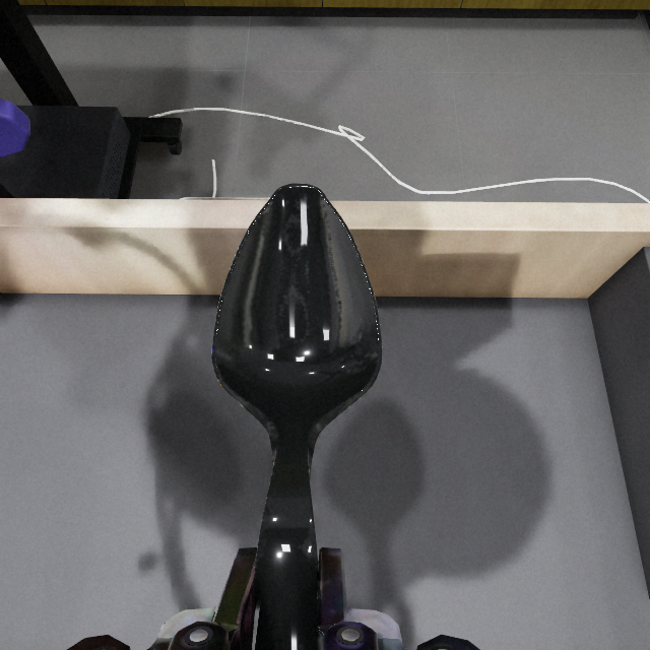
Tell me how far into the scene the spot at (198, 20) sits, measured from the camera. 159.7 cm
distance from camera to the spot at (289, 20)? 159.7 cm
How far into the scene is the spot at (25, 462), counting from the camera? 31.6 cm
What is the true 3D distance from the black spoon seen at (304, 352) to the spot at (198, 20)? 174.9 cm
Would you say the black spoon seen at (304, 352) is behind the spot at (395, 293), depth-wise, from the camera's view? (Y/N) N
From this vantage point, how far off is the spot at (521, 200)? 133.7 cm
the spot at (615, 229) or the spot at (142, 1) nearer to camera the spot at (615, 229)
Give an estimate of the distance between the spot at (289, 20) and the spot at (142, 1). 43.4 cm
